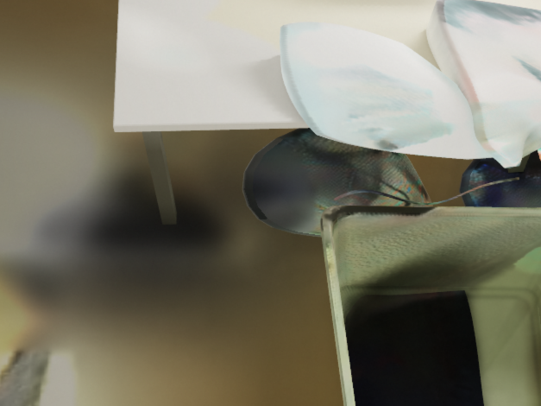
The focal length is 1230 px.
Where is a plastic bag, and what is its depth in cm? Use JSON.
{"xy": [320, 80], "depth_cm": 327.3}
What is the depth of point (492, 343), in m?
3.804
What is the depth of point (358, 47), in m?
3.250
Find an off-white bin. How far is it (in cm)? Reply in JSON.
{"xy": [516, 342], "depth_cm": 380.7}
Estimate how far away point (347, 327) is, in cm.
380.9
